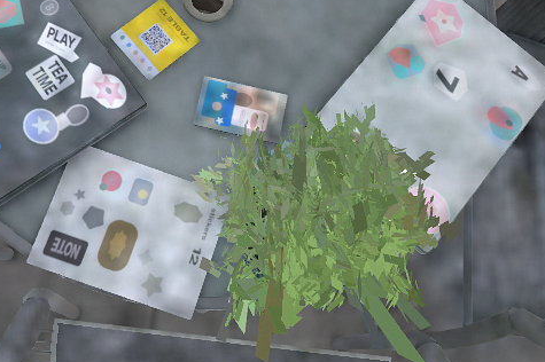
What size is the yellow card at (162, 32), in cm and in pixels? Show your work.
Physical size ≈ 8.9 cm
Opposite edges: (129, 58), (181, 18)
Size in the image = √((181 - 129)² + (58 - 18)²) = 66 px
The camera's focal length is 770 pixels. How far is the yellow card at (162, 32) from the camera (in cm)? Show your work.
Distance = focal length · physical size / size in the image = 770 · 8.9 / 66 = 103.8 cm
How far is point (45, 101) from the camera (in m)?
0.963
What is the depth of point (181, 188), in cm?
97.8
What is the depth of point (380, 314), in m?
0.857
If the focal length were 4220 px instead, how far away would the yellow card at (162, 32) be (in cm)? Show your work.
Distance = focal length · physical size / size in the image = 4220 · 8.9 / 66 = 569.1 cm
